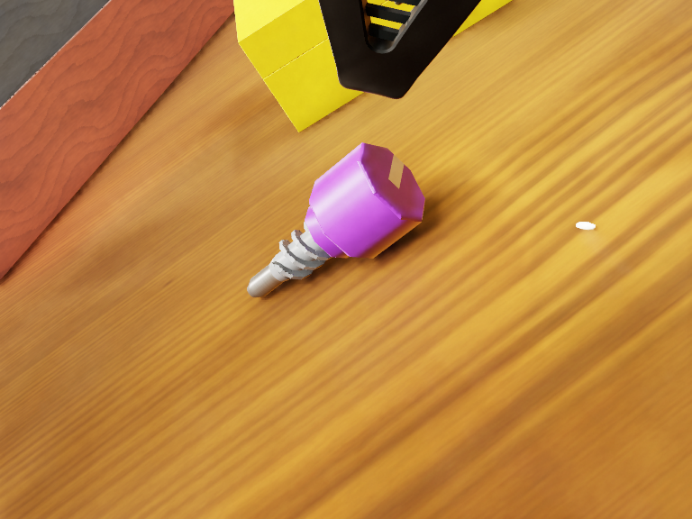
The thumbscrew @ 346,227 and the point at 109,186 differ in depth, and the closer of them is the thumbscrew @ 346,227.
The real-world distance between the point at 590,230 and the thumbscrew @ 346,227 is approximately 6cm.
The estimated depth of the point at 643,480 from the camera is 20cm.
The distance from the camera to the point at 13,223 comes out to 48cm.
